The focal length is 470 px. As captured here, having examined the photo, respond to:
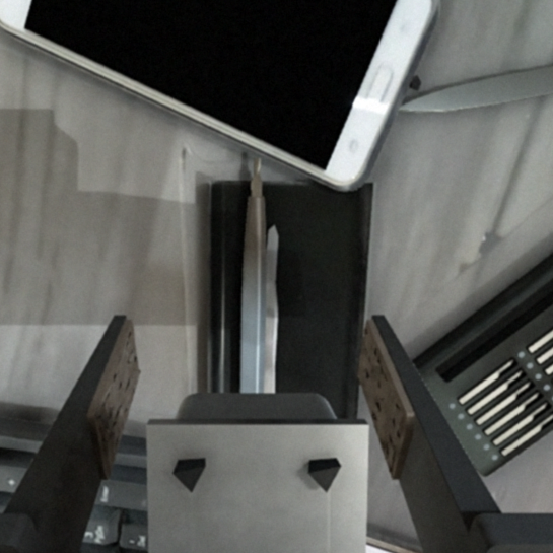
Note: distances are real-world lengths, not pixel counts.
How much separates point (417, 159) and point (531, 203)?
0.169ft

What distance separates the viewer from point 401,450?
0.12 metres

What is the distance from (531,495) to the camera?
0.23 m

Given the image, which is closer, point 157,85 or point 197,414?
point 197,414

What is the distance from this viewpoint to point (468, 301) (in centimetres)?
20.8

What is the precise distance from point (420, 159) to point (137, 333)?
139 mm

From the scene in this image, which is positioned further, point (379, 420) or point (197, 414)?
point (379, 420)

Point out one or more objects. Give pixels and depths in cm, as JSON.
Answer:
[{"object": "white phone", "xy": [295, 11], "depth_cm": 17.1}]

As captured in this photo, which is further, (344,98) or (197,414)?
(344,98)

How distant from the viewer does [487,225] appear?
0.20 meters

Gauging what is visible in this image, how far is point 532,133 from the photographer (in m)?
0.20

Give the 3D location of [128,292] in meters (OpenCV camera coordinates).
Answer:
(-0.064, 0.007, 0.198)

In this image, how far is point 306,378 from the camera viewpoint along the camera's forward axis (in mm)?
208

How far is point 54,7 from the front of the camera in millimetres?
165

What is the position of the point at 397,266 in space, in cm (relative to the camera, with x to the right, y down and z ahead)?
(5.1, -0.4, 20.4)

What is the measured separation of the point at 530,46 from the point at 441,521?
7.02 inches

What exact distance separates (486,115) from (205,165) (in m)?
0.11

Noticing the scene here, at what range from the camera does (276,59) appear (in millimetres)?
174
